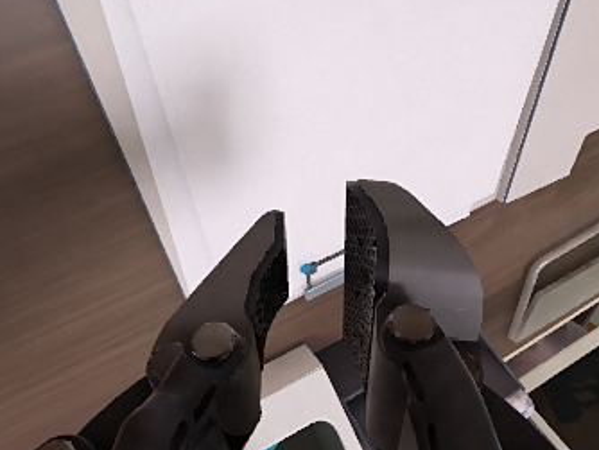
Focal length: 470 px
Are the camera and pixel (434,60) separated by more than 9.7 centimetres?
Yes.

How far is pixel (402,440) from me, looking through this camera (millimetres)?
Depth: 82 millimetres.

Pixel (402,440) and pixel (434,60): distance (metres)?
Straight line: 0.193 metres.

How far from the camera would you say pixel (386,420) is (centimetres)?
Somewhere near 9.6 centimetres.

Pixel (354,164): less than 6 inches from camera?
No.

